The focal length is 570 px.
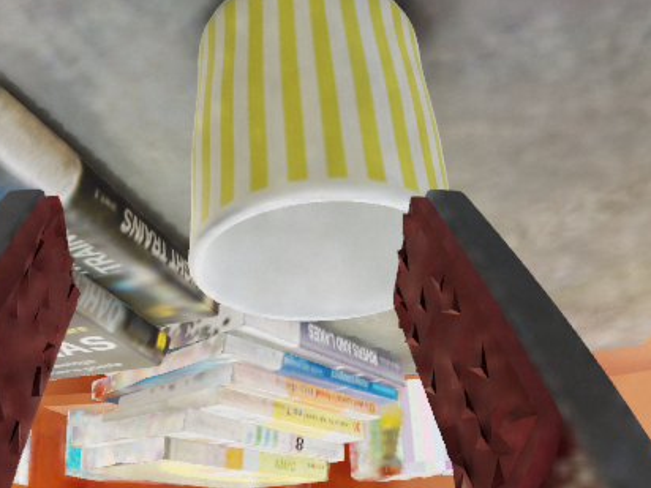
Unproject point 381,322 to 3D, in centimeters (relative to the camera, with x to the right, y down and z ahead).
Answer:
(4.7, 6.5, 46.8)

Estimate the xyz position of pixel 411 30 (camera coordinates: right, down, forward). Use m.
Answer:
(0.031, -0.074, 0.188)

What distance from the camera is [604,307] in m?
0.470

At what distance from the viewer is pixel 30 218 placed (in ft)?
0.192

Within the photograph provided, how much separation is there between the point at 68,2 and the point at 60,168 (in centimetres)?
8.0

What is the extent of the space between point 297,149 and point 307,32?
4.3cm

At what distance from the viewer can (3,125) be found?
0.647 ft

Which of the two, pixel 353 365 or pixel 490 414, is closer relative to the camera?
pixel 490 414

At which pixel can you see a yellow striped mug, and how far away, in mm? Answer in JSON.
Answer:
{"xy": [301, 144], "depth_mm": 136}

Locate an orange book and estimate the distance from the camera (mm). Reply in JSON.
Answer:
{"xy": [335, 405], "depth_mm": 492}

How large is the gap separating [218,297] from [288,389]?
289 millimetres

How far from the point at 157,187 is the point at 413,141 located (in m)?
0.169

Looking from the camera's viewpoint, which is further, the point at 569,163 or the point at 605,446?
the point at 569,163

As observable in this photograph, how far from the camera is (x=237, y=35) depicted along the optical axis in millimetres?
165

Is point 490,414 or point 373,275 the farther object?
point 373,275

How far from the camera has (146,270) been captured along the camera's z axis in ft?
0.962

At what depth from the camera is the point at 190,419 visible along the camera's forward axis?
395 millimetres

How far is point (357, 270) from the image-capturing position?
200mm

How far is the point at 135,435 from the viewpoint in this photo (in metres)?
0.416
